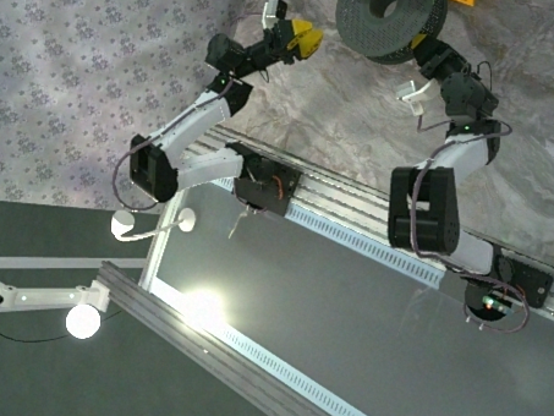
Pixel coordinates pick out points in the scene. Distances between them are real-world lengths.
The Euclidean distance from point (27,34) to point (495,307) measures 112 centimetres.
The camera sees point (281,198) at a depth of 158 centimetres.
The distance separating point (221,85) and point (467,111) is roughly 53 centimetres.
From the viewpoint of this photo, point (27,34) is 133 centimetres away.
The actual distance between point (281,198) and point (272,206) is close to 3 centimetres.
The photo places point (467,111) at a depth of 106 centimetres.
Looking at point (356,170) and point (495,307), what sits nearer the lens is point (495,307).
